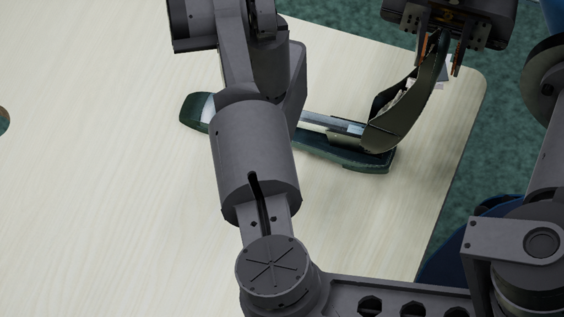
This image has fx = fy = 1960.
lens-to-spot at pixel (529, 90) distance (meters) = 1.7
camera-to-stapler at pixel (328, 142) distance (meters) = 2.2
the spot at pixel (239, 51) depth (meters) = 1.8
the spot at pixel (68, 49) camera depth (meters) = 2.3
